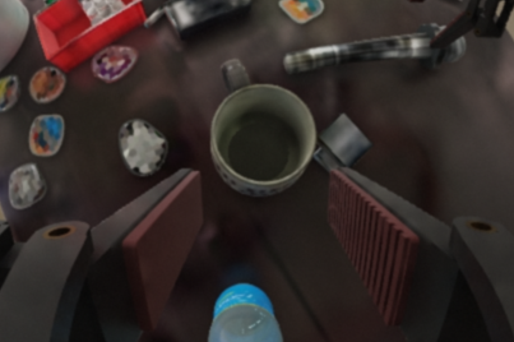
### From the tips of the fingers, how far forward along the approach axis is the mug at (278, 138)?
24.7 centimeters

### What three-part shift, in the hand's frame, reaches the red open box at (59, 42)?
Left 29.2 centimeters, up 15.4 centimeters, forward 28.9 centimeters

### alignment move for the blue drink bottle at (249, 312)?
Left 1.1 centimeters, down 11.7 centimeters

